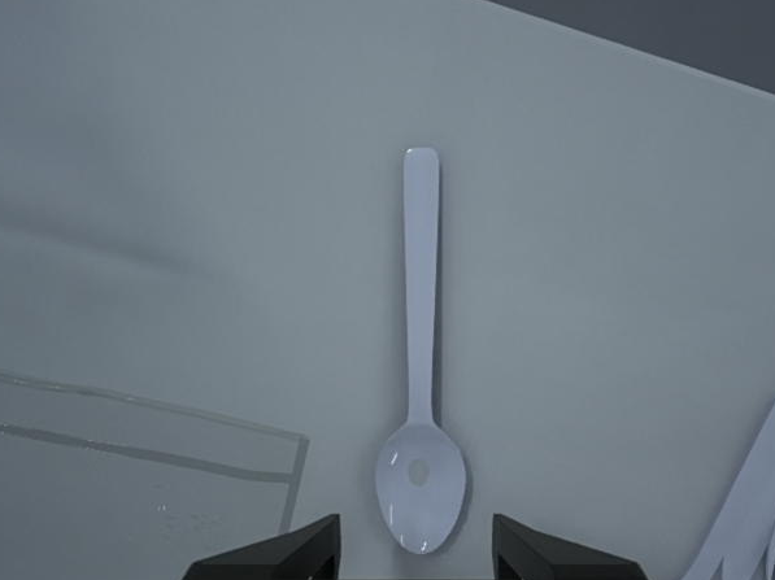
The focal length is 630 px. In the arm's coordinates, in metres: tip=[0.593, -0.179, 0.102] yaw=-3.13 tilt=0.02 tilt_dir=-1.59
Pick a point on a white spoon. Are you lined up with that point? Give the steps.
White spoon: pixel (404, 515)
Going straight down, the gripper lands at: (416, 473)
Gap right in the image ≈ -0.005 m
Gap up in the image ≈ -0.016 m
Image right, in the arm's axes = (cos(yaw), sin(yaw)) = (cos(-3.13), sin(-3.13)) = (-1.000, -0.012)
Image up, in the arm's axes = (-sin(yaw), cos(yaw)) = (0.012, -1.000)
Move = gap right · image right + gap up · image up = -0.005 · (-1.000, -0.012) + (-0.016) · (0.012, -1.000) = (0.005, 0.016) m
Target = tip + move = (0.593, -0.179) + (0.005, 0.016) = (0.598, -0.163) m
Distance to move = √(0.005² + 0.016²) = 0.017 m
Lined up (within 0.02 m)? 0.017 < 0.02, so yes
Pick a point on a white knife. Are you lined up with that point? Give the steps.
White knife: pixel (700, 574)
Going straight down, the gripper lands at: (416, 473)
Gap right in the image ≈ 0.113 m
Gap up in the image ≈ -0.042 m
Image right, in the arm's axes = (cos(yaw), sin(yaw)) = (cos(-3.13), sin(-3.13)) = (-1.000, -0.012)
Image up, in the arm's axes = (-sin(yaw), cos(yaw)) = (0.012, -1.000)
Move = gap right · image right + gap up · image up = 0.113 · (-1.000, -0.012) + (-0.042) · (0.012, -1.000) = (-0.114, 0.041) m
Target = tip + move = (0.593, -0.179) + (-0.114, 0.041) = (0.479, -0.138) m
Distance to move = √((-0.114)² + 0.041²) = 0.121 m
Lined up (within 0.02 m)? 0.121 ≥ 0.02, so no
